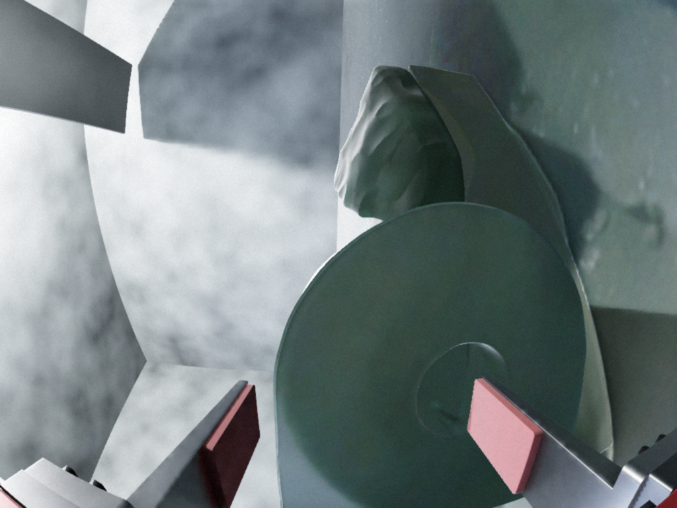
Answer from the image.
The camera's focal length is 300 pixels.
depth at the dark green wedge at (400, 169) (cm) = 29.2
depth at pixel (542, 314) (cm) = 11.4
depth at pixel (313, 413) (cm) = 10.5
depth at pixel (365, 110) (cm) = 38.6
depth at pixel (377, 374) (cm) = 10.7
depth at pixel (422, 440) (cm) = 10.7
